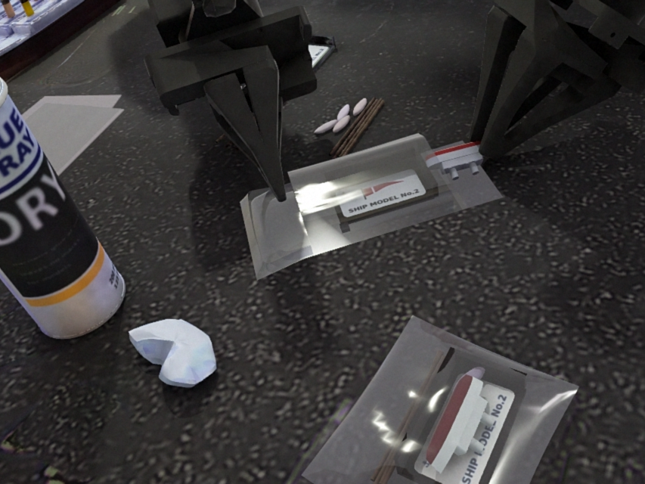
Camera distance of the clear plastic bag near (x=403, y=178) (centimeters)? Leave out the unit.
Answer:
36.6
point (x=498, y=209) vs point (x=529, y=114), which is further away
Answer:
point (x=529, y=114)
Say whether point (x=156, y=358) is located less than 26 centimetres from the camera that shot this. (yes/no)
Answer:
No
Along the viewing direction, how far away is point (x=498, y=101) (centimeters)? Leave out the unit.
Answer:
35.8
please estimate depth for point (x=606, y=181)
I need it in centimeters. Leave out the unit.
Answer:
36.7
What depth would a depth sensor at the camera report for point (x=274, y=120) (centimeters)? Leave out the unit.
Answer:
37.6
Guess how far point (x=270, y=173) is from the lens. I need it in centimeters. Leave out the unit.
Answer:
38.1
